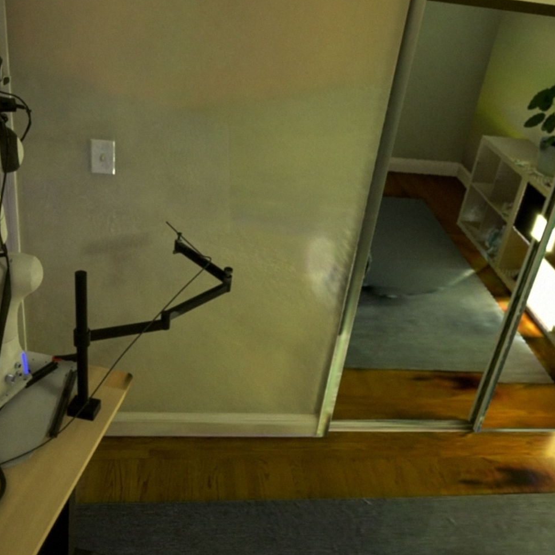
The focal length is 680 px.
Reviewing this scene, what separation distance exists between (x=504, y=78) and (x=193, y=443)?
1996 mm

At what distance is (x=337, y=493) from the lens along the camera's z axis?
2.915 m

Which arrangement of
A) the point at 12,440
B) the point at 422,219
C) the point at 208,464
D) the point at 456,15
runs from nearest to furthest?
the point at 12,440
the point at 456,15
the point at 422,219
the point at 208,464

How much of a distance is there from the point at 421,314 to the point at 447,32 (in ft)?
3.946

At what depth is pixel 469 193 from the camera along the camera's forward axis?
8.950 feet

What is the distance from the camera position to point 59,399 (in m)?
1.891

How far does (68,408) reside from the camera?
1832mm

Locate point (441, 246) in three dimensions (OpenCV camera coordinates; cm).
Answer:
(68.9, -12.8, 284.1)

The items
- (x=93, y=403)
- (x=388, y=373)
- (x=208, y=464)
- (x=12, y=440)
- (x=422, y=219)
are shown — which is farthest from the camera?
(x=388, y=373)

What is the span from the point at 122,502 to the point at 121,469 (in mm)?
178

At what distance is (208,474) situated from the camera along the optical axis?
2.912 m

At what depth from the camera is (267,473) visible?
2961 mm

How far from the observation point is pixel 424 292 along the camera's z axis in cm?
295.0

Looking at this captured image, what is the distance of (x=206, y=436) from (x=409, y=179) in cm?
146.3

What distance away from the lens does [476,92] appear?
2.512m

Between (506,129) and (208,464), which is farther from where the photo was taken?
(208,464)

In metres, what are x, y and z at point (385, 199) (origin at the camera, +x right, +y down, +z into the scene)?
(0.430, -0.307, 2.692)

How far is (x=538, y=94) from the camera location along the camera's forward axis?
8.361 feet

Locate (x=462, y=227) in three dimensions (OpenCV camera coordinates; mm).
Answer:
(766, -207, 2805)

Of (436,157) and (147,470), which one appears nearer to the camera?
(436,157)

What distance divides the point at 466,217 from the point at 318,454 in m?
1.247

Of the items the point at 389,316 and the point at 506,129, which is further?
the point at 389,316

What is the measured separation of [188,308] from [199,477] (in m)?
1.266
